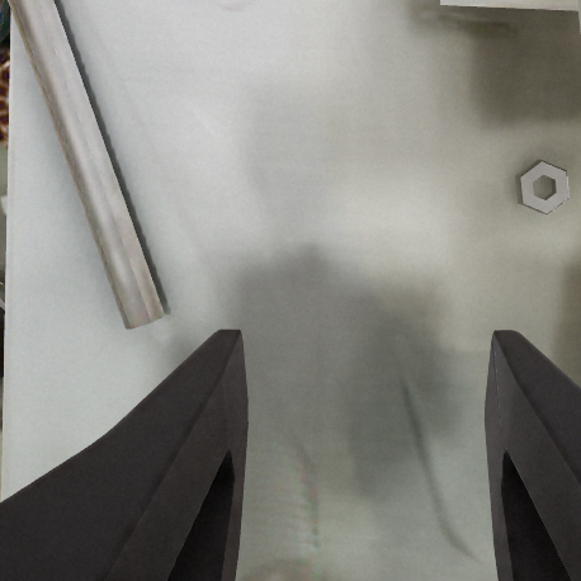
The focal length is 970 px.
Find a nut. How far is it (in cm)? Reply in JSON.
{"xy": [524, 182], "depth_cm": 17.7}
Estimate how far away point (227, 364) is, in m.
0.103
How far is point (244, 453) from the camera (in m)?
0.118
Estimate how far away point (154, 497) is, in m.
0.073
